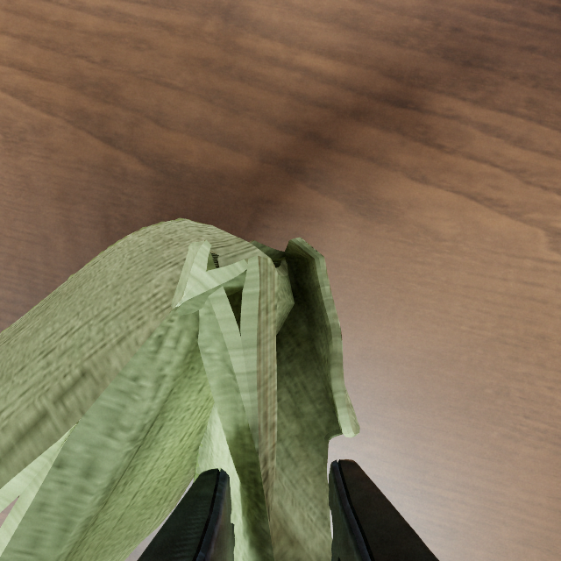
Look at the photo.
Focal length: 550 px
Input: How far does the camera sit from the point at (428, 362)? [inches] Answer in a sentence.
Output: Seen from the camera, the point at (428, 362) lies at a depth of 9.2 inches.
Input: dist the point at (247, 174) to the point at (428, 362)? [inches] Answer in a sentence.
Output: The estimated distance from the point at (428, 362) to the point at (247, 174) is 4.4 inches.
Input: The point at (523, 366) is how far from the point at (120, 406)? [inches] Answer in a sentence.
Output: The estimated distance from the point at (523, 366) to the point at (120, 406) is 7.5 inches.
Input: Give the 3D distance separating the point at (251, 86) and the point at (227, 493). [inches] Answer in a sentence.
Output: Going straight from the point at (251, 86) to the point at (227, 493) covers 7.2 inches.
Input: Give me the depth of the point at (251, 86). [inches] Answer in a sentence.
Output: The depth of the point at (251, 86) is 9.1 inches.
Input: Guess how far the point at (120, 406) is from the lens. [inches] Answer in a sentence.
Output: The range from the camera to the point at (120, 406) is 3.4 inches.
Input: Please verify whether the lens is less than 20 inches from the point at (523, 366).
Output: yes
